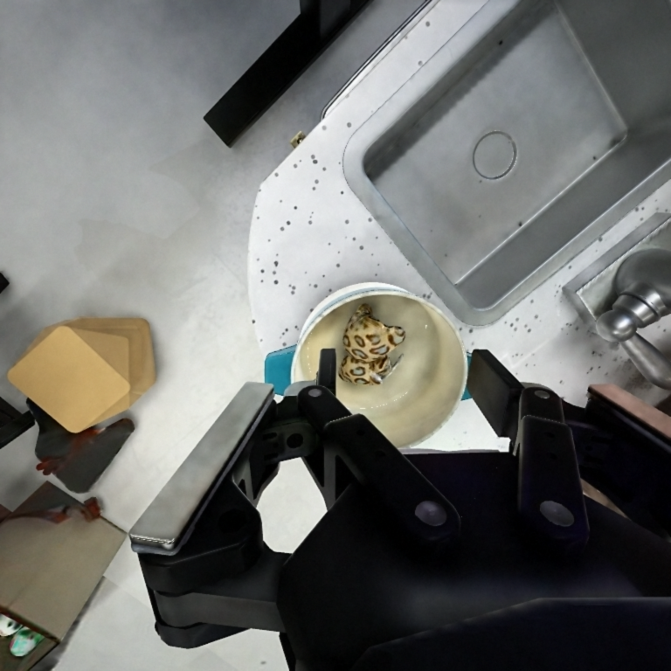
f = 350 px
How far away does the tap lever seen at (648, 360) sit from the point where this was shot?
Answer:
25.9 cm
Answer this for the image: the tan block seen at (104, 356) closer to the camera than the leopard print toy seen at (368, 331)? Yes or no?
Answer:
No
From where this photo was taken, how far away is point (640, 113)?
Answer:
30.4 cm
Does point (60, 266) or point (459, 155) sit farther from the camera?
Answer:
Point (60, 266)
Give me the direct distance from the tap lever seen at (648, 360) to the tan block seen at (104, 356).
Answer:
81.8 cm
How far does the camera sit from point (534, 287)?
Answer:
29.2 cm
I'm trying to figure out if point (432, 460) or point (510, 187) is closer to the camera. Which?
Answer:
Point (432, 460)
